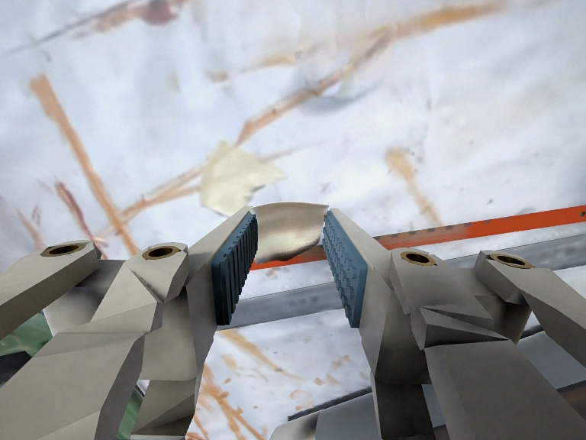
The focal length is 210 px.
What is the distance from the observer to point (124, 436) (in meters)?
0.201

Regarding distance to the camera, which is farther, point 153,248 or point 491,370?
point 153,248

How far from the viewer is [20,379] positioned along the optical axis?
0.017 m

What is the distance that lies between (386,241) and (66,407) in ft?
0.530

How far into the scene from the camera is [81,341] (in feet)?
0.070

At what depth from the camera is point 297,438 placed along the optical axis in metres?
0.172

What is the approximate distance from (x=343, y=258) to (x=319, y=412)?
21.2cm

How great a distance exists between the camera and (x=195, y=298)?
0.138 ft

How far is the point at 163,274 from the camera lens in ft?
0.108

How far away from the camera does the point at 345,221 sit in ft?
0.268

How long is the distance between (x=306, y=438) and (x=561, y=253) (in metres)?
0.243

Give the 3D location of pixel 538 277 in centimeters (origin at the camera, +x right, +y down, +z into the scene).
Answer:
(4.2, 1.0, 3.6)

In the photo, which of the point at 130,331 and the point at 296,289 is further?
the point at 296,289

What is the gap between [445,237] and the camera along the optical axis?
152mm

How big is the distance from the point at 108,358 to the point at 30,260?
3.3cm

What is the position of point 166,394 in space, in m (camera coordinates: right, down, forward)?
(-0.025, 0.034, 0.041)
